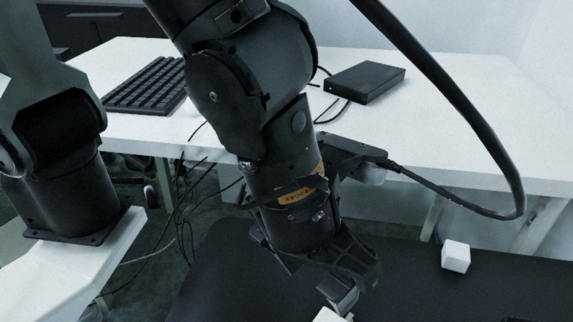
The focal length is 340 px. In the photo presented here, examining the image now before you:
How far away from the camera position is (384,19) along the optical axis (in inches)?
3.12

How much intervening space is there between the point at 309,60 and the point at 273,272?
0.361 meters

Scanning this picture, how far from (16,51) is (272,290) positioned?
0.379 metres

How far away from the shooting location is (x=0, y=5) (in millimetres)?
248

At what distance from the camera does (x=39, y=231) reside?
1.233ft

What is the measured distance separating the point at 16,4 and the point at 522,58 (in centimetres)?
102.8

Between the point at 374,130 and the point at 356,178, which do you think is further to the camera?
the point at 374,130

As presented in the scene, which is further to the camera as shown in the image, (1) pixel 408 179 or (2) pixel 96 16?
(2) pixel 96 16

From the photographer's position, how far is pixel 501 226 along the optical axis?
2.921 ft

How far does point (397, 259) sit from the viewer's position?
50.1cm

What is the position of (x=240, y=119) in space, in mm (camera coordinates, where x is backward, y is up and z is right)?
(-181, 22, -25)

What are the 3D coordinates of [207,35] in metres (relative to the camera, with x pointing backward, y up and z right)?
(-0.168, 0.063, -0.040)

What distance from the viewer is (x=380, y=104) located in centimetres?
70.7

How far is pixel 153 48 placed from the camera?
1.017 meters

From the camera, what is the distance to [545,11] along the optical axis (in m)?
0.787

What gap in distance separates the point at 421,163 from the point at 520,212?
1.377 ft

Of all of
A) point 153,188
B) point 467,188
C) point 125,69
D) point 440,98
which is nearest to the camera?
point 440,98
